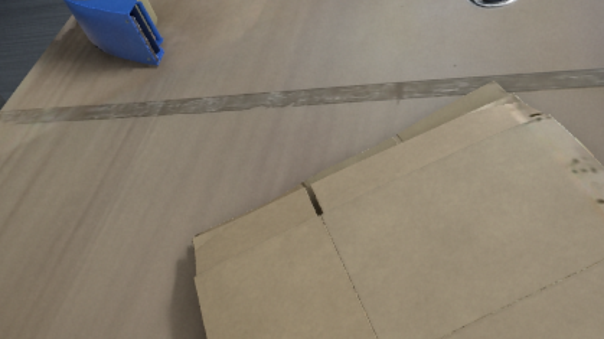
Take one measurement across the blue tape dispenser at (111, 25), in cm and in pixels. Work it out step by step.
True span ≈ 8.8 cm
Edges: (90, 40), (148, 2)
Span in the image = √((148 - 90)² + (40 - 2)²) = 69 px
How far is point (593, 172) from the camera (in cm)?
43.2
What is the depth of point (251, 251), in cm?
45.4
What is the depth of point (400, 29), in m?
0.662
